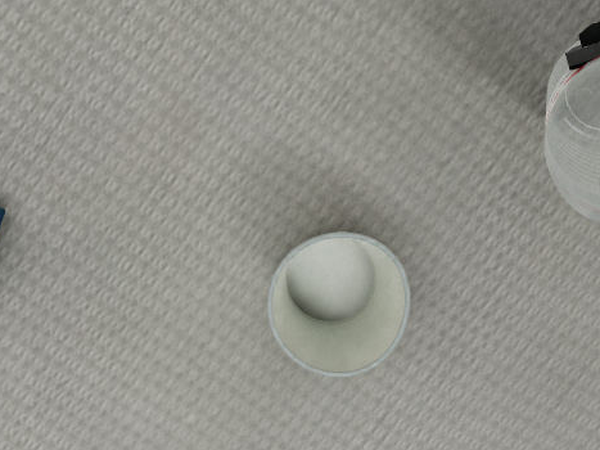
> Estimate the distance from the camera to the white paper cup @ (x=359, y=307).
That's 438 millimetres.
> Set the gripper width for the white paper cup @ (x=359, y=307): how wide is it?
It's about 70 millimetres across.
